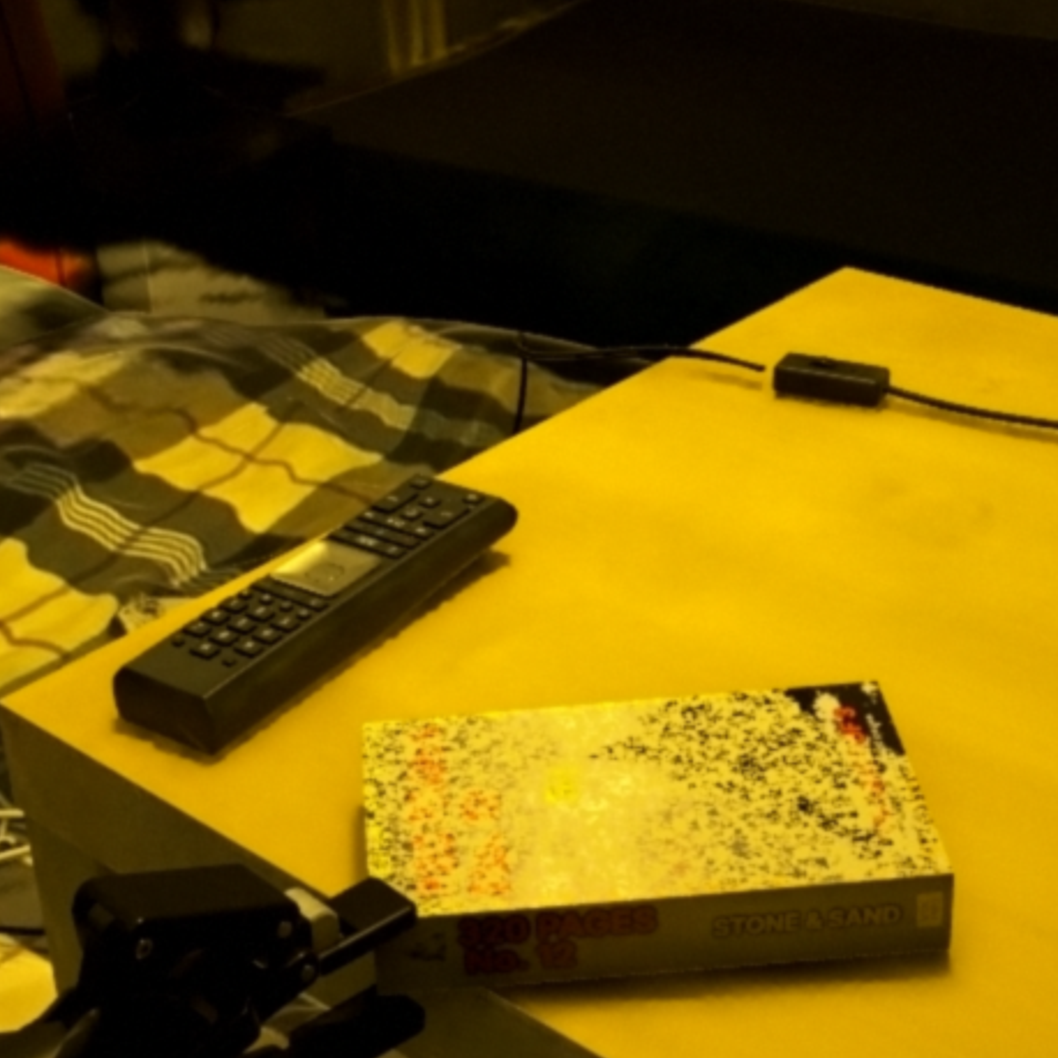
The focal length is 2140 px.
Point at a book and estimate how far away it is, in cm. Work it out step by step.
Position in the image: (657, 805)
Edges: (367, 859), (930, 813)
Size in the image = √((930 − 367)² + (859 − 813)²) = 565 px
Real size ≈ 17.0 cm
Distance = focal length × real size ÷ size in the image = 2140 × 17.0 ÷ 565 = 64.4 cm
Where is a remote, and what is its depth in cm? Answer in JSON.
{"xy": [403, 532], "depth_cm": 84.3}
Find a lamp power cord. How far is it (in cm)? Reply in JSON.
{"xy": [821, 380], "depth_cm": 96.8}
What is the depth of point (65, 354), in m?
2.141
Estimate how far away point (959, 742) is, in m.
0.728
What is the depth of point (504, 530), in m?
0.862
